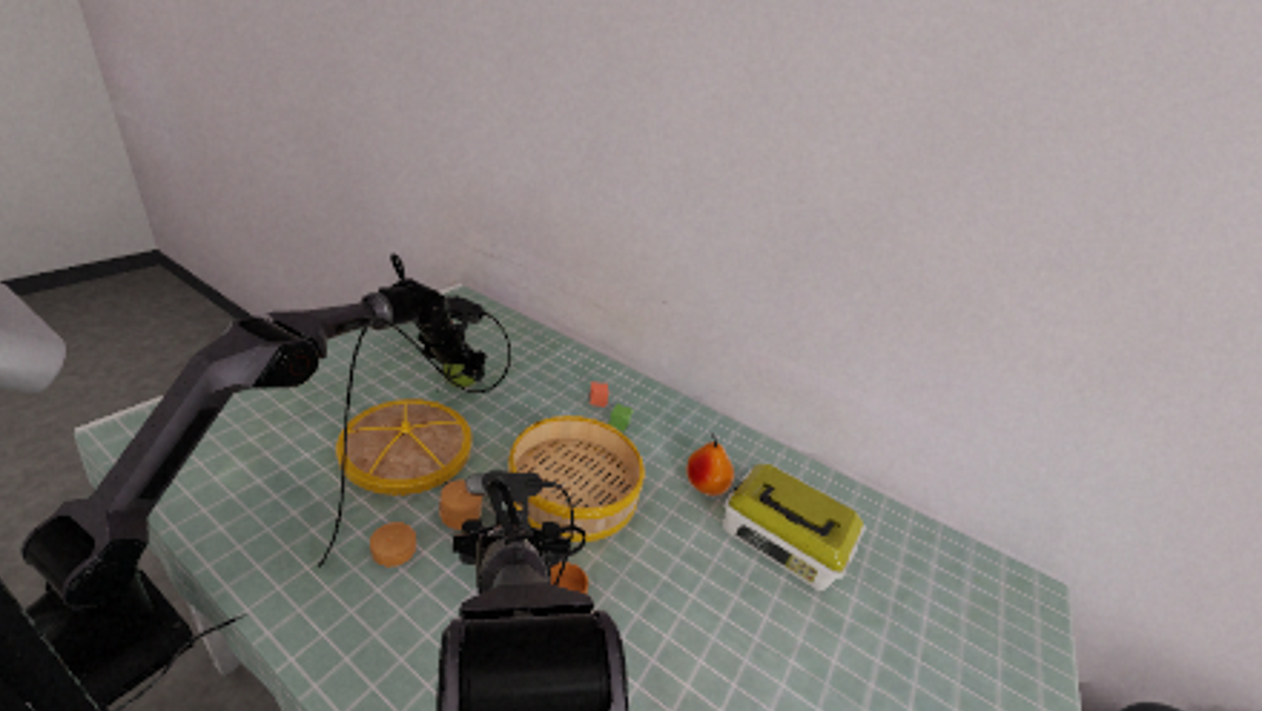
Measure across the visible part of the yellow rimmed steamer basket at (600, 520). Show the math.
Real size ~ 22.5 cm
Edges: (534, 424), (633, 512)
Apparent size = sqrt((633 - 534)**2 + (512 - 424)**2) = 132 px
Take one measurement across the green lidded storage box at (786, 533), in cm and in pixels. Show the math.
Real size ~ 12.7 cm
Edges: (771, 558), (814, 490)
Apparent size = sqrt((814 - 771)**2 + (558 - 490)**2) = 80 px
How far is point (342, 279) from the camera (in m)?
1.838
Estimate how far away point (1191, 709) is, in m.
0.846
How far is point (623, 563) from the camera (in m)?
0.795
